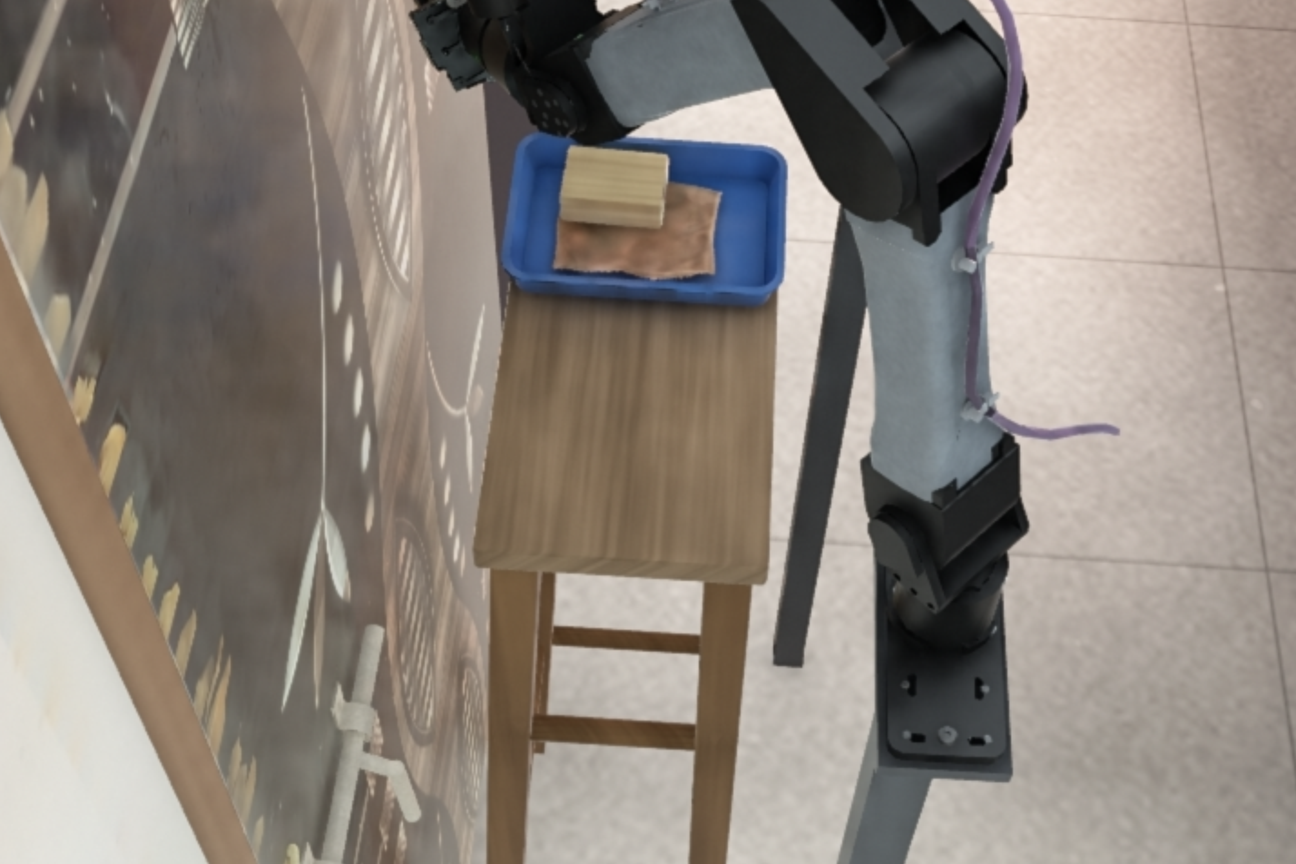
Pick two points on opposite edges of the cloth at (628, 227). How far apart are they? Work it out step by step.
True size ≈ 13.5 cm
Edges: (557, 221), (712, 236)
Size in the image = √((712 − 557)² + (236 − 221)²) = 156 px
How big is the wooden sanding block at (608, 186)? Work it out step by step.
True size ≈ 8.9 cm
Edges: (562, 182), (666, 192)
Size in the image = √((666 − 562)² + (192 − 182)²) = 104 px
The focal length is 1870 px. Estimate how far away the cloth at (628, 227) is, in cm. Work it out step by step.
Depth = focal length × true size / size in the image = 1870 × 13.5 / 156 = 161.8 cm
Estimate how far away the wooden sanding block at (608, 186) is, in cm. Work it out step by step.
Depth = focal length × true size / size in the image = 1870 × 8.9 / 104 = 160.0 cm
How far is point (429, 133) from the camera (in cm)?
171.6
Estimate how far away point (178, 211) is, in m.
0.948
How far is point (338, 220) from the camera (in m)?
1.342
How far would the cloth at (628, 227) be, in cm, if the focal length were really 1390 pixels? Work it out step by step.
Depth = focal length × true size / size in the image = 1390 × 13.5 / 156 = 120.3 cm
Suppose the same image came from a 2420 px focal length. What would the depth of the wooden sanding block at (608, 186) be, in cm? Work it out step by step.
Depth = focal length × true size / size in the image = 2420 × 8.9 / 104 = 207.1 cm
